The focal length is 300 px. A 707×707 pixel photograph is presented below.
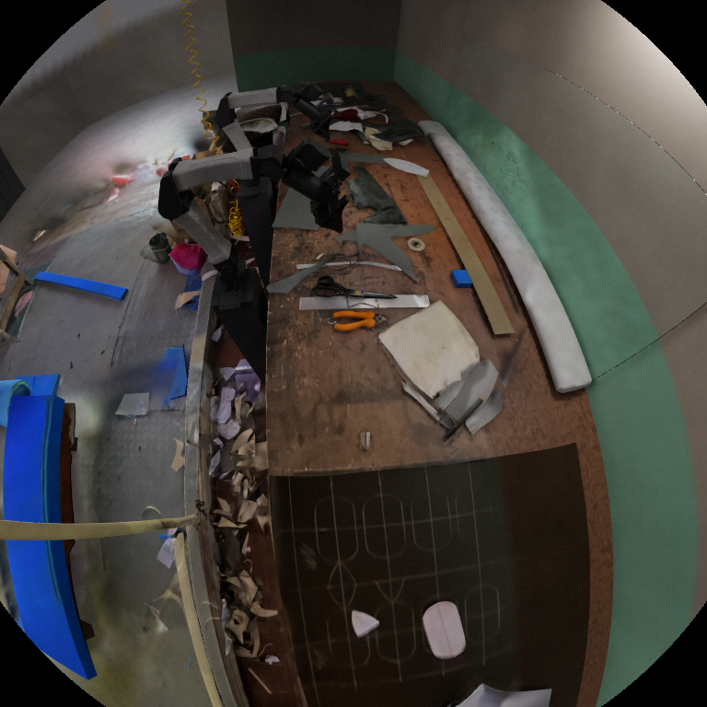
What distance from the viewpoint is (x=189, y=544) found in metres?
1.107

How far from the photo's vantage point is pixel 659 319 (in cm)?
47.2

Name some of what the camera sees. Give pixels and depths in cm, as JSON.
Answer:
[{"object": "scissors", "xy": [323, 285], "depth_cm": 89.2}, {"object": "dark sheet", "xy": [534, 519], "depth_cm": 61.2}, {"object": "small white triangle", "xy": [366, 620], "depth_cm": 50.1}, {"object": "gray scrap", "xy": [449, 395], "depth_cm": 76.0}, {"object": "long white roll", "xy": [544, 312], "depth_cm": 82.7}, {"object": "orange pliers", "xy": [373, 320], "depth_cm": 82.9}]

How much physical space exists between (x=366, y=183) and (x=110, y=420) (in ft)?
6.815

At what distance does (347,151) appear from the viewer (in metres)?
1.284

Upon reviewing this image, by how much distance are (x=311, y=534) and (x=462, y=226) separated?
1.171 metres

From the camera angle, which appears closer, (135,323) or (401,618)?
(401,618)

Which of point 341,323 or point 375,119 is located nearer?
point 341,323

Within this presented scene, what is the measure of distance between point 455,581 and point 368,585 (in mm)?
214

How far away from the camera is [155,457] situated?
141.8 centimetres

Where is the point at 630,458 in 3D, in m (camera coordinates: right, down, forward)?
(0.818, 0.312, 0.568)

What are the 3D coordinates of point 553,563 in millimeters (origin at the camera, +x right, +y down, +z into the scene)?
(559, 588, 549)

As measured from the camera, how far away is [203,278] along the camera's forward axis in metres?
1.772

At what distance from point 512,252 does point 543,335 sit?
1.111ft

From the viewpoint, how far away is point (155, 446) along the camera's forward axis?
1446 millimetres

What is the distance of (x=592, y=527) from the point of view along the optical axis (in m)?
0.591

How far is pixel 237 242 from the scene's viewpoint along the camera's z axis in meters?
2.070

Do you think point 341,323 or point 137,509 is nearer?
point 341,323
